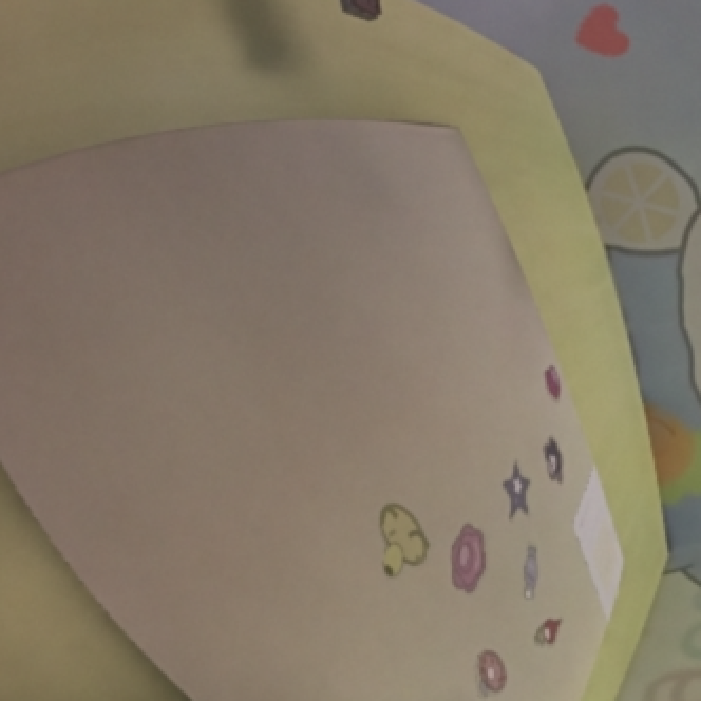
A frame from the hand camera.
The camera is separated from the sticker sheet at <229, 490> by 11.0 cm.
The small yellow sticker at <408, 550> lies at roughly 14.2 cm from the camera.
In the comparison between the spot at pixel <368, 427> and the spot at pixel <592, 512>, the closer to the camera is the spot at pixel <368, 427>.
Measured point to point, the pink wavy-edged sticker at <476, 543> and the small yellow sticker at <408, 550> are 3.8 cm apart.
